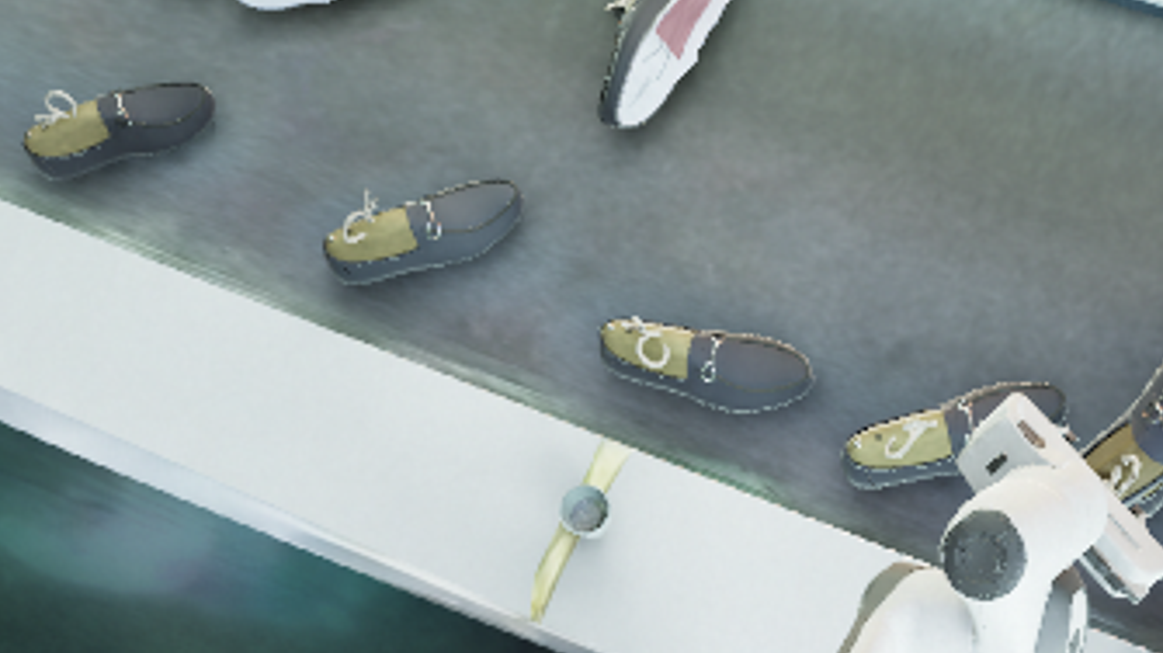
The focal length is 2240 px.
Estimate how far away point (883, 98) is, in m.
2.484
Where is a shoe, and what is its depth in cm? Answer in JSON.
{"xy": [390, 234], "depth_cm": 252.5}
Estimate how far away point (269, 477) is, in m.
2.543
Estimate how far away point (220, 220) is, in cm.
267.5
